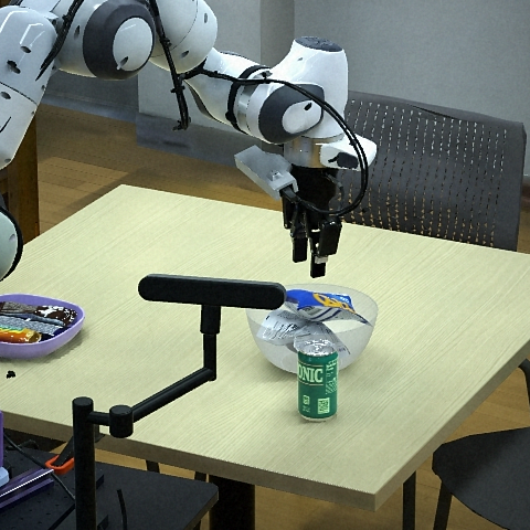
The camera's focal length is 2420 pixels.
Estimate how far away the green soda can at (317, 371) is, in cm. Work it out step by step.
Real span ≈ 11.5 cm
Opposite edges: (317, 340), (317, 420)
Span in pixels = 420 − 340 = 80 px
Depth = focal length × real span ÷ span in pixels = 2420 × 11.5 ÷ 80 = 347.9 cm
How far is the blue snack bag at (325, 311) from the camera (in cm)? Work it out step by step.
Real span ≈ 4.6 cm
Opposite edges: (324, 322), (327, 292)
Span in pixels = √((327 − 324)² + (322 − 292)²) = 30 px
Depth = focal length × real span ÷ span in pixels = 2420 × 4.6 ÷ 30 = 371.1 cm
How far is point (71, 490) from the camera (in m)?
3.164
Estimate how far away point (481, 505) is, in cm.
376.2
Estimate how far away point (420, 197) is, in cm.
438.4
